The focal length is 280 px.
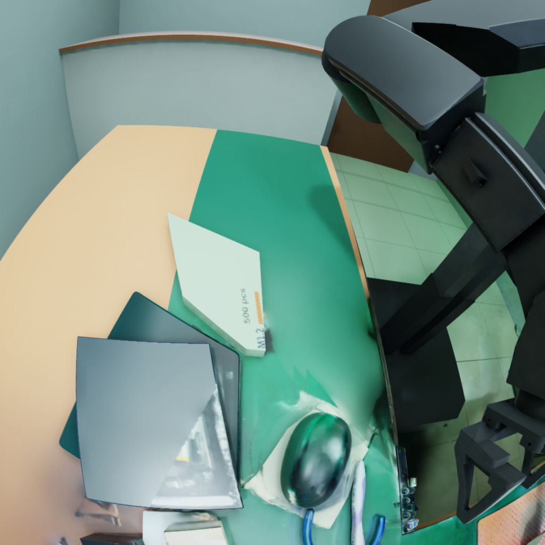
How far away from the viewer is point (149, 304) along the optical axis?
0.307 m

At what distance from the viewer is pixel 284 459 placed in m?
0.224

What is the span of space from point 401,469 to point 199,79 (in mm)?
1743

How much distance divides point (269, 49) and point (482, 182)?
146.6 cm

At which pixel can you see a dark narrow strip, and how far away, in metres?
(406,498), 0.212 metres

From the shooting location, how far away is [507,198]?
16.1 centimetres

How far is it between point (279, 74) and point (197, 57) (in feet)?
1.509

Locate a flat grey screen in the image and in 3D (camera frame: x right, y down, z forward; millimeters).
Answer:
(148, 454), at (-106, 156, 189)

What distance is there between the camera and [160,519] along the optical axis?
173mm

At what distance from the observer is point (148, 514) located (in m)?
0.173

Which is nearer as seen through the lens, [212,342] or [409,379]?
[212,342]

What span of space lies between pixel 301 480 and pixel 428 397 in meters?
0.827

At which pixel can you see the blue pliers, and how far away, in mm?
[308,521], 189 mm

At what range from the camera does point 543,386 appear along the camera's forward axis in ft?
0.386

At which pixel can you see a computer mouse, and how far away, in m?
(324,433), 0.230 m

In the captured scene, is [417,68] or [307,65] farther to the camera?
[307,65]

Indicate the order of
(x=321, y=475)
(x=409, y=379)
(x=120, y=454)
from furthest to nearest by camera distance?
(x=409, y=379) → (x=321, y=475) → (x=120, y=454)

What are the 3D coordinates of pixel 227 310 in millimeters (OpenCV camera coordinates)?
(-52, 44, 316)

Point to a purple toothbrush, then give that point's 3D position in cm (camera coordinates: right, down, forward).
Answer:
(358,497), at (8.6, 22.6, 20.7)

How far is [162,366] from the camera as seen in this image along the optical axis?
0.243 metres

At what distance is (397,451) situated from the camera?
0.254 m

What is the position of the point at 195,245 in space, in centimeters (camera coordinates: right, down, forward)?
(-10.6, -3.7, 37.1)
